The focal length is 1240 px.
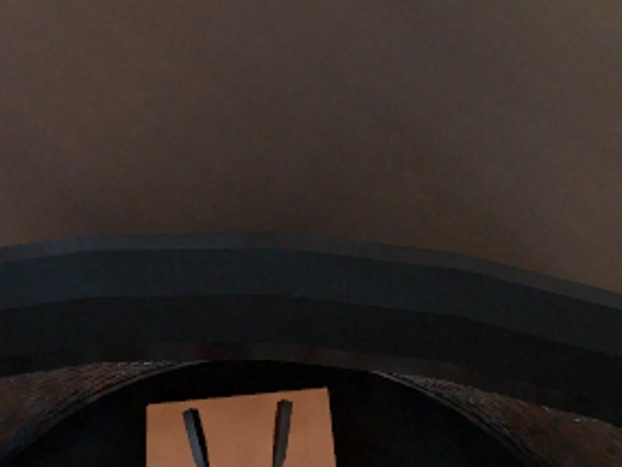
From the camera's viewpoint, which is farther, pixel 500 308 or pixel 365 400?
pixel 365 400

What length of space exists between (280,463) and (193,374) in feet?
0.05

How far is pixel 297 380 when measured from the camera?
0.13 meters

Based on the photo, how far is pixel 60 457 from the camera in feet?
0.44

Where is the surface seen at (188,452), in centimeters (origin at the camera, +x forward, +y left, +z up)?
(12.8, 1.2, -2.2)

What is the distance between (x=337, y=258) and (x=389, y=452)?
0.10 meters

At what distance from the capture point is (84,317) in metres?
0.04

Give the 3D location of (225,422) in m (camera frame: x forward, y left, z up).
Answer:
(0.130, 0.009, -0.020)

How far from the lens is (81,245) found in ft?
0.13

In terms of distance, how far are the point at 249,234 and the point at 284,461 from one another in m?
0.09

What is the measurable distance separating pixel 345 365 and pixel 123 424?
9.7 cm

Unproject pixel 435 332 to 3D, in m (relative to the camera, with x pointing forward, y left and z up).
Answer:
(0.039, -0.004, -0.003)

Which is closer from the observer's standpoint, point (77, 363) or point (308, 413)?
point (77, 363)

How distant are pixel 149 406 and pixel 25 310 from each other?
95 mm

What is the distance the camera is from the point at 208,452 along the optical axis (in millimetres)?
128

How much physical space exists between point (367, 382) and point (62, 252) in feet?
0.32

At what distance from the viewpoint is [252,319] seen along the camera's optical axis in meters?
0.04

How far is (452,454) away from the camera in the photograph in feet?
0.44

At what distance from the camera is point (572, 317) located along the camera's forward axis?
1.55 inches

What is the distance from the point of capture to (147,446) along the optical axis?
0.423ft
